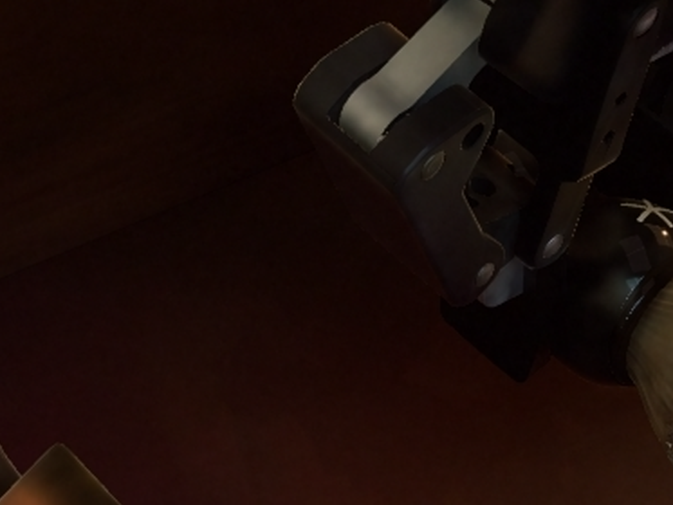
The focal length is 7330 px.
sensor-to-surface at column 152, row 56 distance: 4.7 ft
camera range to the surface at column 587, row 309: 4.3 ft
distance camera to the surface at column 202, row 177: 4.8 ft
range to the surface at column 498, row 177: 4.3 ft
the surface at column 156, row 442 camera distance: 4.6 ft
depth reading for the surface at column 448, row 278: 4.2 ft
